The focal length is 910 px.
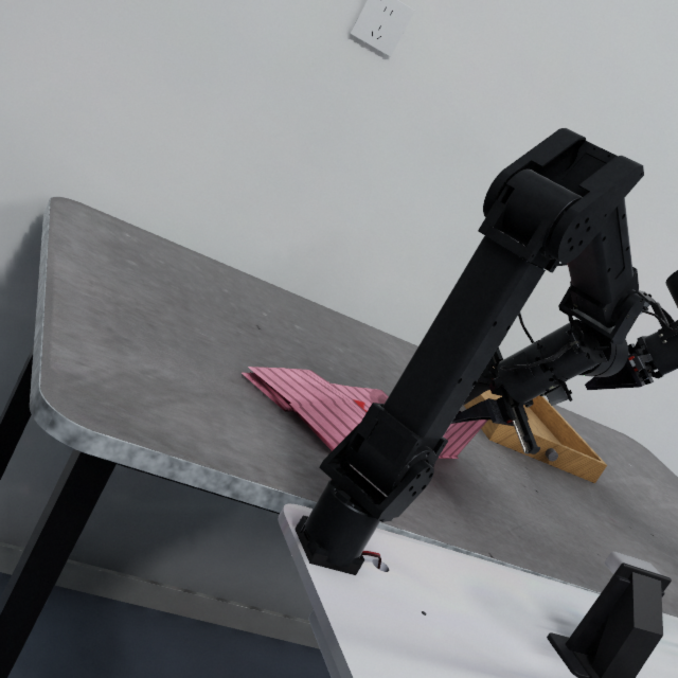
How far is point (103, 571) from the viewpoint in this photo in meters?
1.846

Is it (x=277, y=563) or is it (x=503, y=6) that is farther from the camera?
(x=277, y=563)

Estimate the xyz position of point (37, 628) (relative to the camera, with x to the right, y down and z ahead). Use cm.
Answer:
(-56.1, 54.0, 169.7)

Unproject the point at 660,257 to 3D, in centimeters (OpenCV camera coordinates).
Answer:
(67.0, -16.9, 189.8)

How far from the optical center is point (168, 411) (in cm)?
98.5

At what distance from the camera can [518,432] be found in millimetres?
1065

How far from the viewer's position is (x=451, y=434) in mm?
1240

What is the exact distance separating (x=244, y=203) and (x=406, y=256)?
1.093ft

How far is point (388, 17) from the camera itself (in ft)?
5.037

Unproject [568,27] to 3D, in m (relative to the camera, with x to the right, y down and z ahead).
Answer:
(0.412, -0.560, 1.636)

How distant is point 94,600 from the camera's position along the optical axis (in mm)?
1850

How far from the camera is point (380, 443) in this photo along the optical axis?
2.752 feet

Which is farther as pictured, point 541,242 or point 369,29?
point 369,29

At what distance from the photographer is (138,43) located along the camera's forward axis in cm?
145.8

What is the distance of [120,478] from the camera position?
177.8cm

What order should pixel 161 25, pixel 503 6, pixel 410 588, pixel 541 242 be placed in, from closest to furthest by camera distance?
pixel 541 242
pixel 410 588
pixel 161 25
pixel 503 6

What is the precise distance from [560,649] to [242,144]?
99.7cm

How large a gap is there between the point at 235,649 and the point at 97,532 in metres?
0.397

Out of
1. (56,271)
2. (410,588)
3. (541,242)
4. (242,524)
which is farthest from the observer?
(242,524)

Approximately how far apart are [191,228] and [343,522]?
2.939 feet

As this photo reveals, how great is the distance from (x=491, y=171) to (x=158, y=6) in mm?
667

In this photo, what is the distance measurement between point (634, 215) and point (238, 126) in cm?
82.4

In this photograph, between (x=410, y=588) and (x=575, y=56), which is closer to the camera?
(x=410, y=588)
